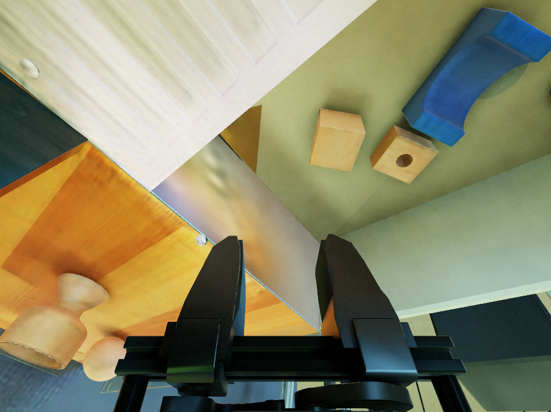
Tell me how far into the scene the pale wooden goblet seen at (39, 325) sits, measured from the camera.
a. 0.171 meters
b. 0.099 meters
a.
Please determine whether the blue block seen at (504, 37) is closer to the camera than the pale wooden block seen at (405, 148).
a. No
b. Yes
b.
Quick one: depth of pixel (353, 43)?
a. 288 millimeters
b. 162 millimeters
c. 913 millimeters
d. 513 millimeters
b.
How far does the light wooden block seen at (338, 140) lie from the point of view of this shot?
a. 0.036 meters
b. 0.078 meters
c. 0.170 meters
c.
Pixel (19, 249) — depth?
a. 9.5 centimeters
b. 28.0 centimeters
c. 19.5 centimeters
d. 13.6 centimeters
c.
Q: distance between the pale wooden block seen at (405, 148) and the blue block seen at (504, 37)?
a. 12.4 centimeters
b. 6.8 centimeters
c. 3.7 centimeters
b.
